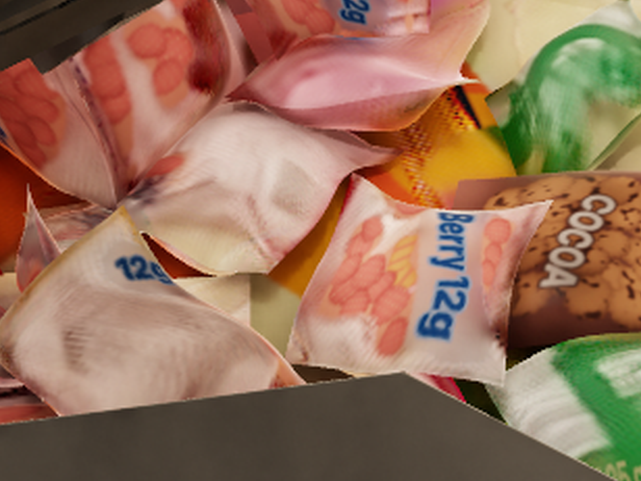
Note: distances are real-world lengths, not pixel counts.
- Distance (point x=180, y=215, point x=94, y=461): 14.6 in
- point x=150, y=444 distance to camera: 18.6 in
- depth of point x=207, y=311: 30.0 in
